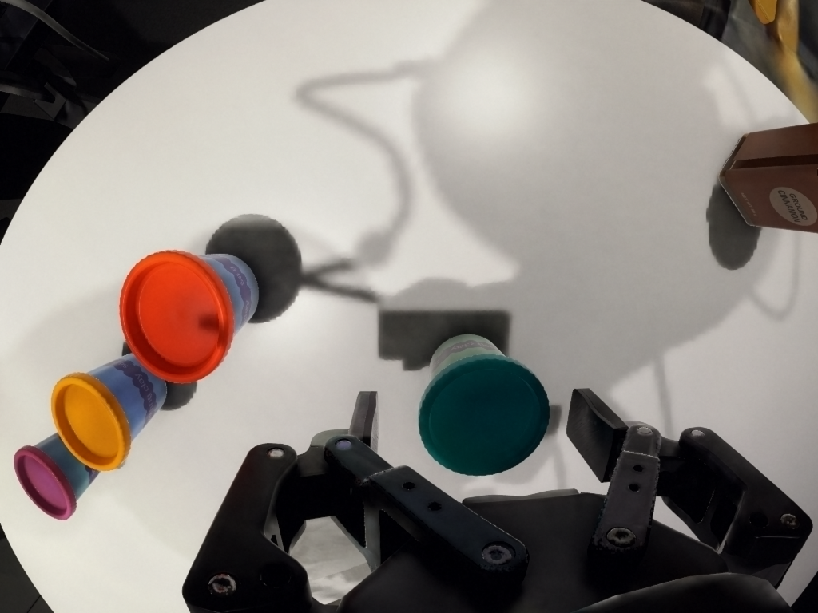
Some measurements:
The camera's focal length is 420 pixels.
Aiming the tool tip at the spot at <72, 59> without moving forward requires twenty-nine centimetres left and twenty-two centimetres up.
The gap between the jaw tips and the spot at <355, 567> is about thirteen centimetres.
The depth of the spot at <743, 145> is seventeen centimetres.
Depth-wise, along the approach, the spot at <72, 59> lies in front of the fingers by ten centimetres.
